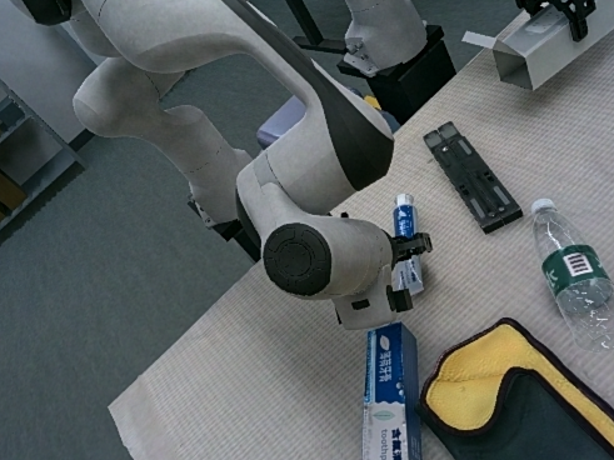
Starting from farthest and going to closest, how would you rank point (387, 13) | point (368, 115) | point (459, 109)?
point (387, 13) → point (459, 109) → point (368, 115)

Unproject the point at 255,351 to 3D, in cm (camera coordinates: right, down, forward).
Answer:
(-8.4, 19.9, 89.7)

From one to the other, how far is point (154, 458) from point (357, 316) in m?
0.446

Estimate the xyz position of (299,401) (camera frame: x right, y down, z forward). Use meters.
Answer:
(-0.011, 0.247, 0.788)

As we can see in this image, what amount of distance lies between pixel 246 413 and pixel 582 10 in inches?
30.12

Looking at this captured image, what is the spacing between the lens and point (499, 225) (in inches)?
31.83

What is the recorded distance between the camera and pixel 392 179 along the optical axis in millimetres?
1006

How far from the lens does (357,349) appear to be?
0.799m

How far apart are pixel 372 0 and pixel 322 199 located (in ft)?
2.411

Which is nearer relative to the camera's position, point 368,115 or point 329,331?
point 368,115

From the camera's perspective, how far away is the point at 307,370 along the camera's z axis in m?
0.819

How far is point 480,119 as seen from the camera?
3.260 feet

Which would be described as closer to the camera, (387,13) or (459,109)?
(459,109)

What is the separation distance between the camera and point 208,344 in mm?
968

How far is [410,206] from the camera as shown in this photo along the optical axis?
884mm

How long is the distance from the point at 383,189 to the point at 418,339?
12.93 inches

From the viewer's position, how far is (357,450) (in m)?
0.696

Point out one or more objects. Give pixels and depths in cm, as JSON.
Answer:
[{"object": "black folding stand", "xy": [498, 204], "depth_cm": 82.2}, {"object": "clear plastic bottle", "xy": [598, 319], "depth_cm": 58.6}, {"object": "grey box", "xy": [532, 66], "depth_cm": 86.0}]
